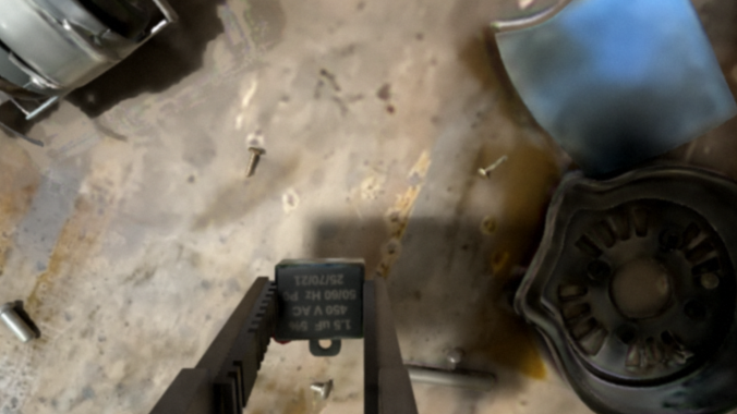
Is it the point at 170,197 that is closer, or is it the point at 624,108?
the point at 624,108

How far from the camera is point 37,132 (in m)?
0.216

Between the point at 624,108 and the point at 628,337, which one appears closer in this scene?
the point at 624,108

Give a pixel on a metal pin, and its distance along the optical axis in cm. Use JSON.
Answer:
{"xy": [443, 377], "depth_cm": 21.9}

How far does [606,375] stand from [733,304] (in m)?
0.071

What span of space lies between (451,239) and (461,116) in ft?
0.201

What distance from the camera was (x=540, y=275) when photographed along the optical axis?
0.209m

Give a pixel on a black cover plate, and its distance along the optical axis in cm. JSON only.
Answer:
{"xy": [736, 363], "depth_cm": 21.3}

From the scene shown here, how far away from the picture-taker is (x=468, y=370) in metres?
0.226

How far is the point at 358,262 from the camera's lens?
141mm

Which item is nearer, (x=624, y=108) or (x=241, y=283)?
(x=624, y=108)

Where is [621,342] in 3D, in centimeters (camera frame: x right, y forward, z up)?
(12.6, 22.2, -6.7)

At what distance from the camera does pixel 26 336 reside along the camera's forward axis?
8.52 inches

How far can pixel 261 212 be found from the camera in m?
0.220

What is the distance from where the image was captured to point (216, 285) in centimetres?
22.2

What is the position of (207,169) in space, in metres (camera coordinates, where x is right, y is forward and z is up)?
(-0.080, 0.218, 0.019)

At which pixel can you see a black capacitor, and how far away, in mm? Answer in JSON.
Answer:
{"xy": [337, 287], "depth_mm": 139}

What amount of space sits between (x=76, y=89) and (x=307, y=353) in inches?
6.86

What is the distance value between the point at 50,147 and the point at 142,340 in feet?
0.350

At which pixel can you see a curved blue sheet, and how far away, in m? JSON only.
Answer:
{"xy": [649, 59], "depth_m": 0.196}

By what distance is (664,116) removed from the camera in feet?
0.651
